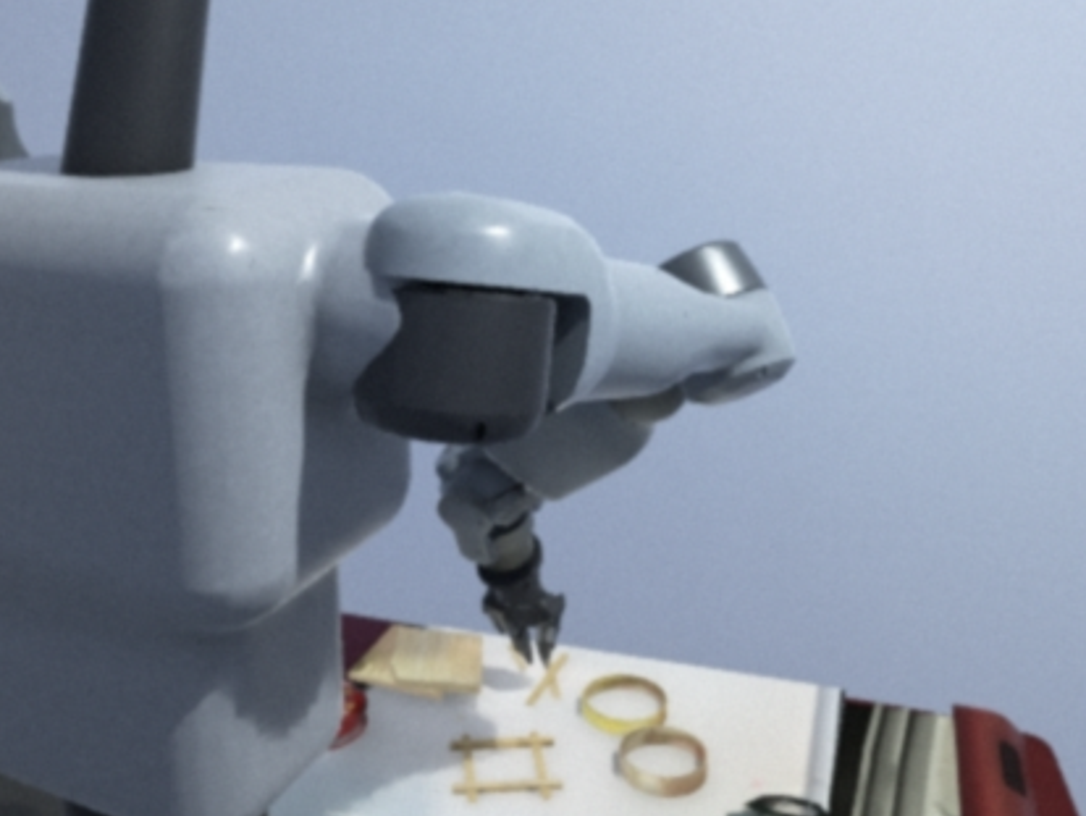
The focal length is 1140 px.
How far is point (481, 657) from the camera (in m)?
1.369
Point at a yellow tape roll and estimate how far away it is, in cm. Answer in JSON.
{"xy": [641, 686], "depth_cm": 132.0}
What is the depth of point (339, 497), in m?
0.614
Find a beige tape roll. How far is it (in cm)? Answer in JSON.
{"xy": [696, 743], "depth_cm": 119.8}
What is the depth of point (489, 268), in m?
0.535
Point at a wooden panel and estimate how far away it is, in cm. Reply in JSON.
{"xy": [455, 673], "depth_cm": 133.5}
